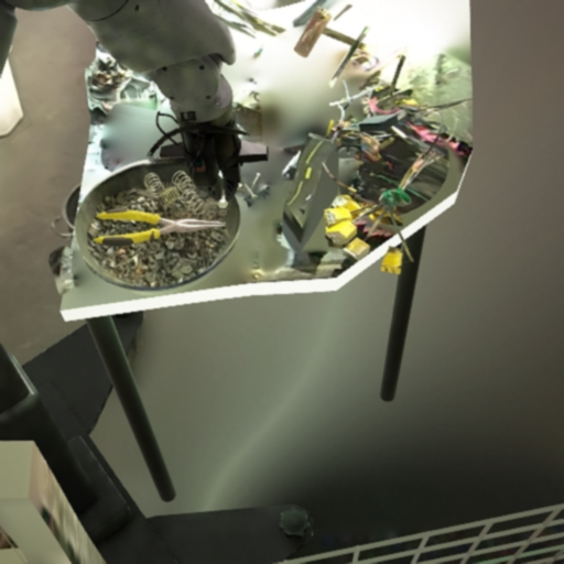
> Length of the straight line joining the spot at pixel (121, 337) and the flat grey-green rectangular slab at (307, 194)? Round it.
About 108 centimeters.
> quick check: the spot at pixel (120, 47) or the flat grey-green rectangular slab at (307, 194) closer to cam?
The spot at pixel (120, 47).
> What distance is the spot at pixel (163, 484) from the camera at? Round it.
About 183 centimeters.
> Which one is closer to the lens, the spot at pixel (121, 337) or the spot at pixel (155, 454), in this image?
The spot at pixel (155, 454).
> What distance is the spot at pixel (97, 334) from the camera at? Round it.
About 130 centimeters.
